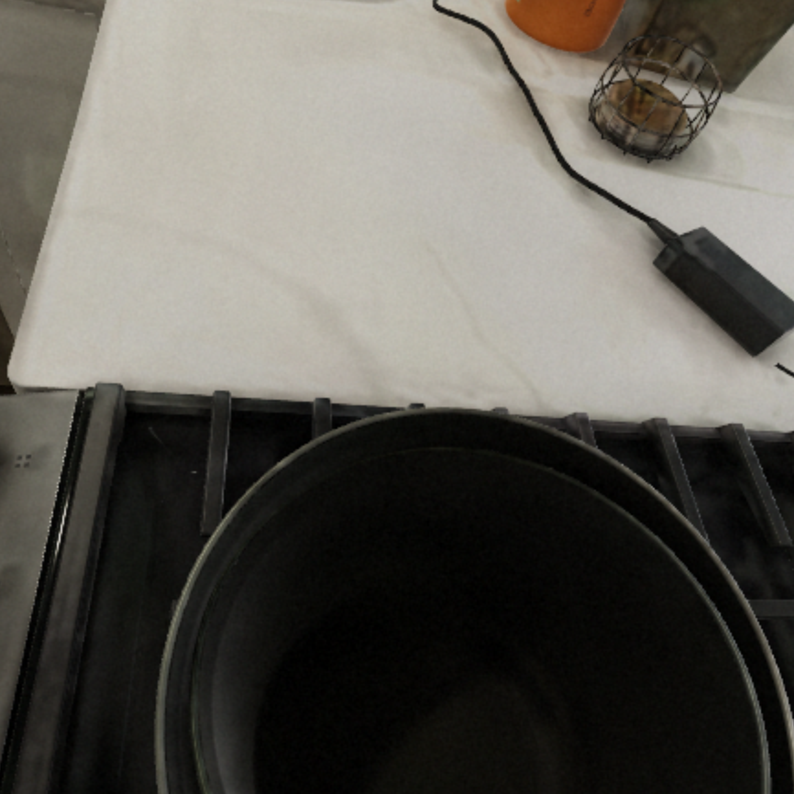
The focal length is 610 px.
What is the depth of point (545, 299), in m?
0.50
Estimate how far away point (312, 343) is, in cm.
43.1
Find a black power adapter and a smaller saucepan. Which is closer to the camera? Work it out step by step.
Black power adapter: at (692, 266), depth ≈ 52.2 cm
Smaller saucepan: at (415, 745), depth ≈ 27.5 cm
Comparison: 27.5 < 52.2
Closer to the camera: smaller saucepan
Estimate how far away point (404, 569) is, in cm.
28.9
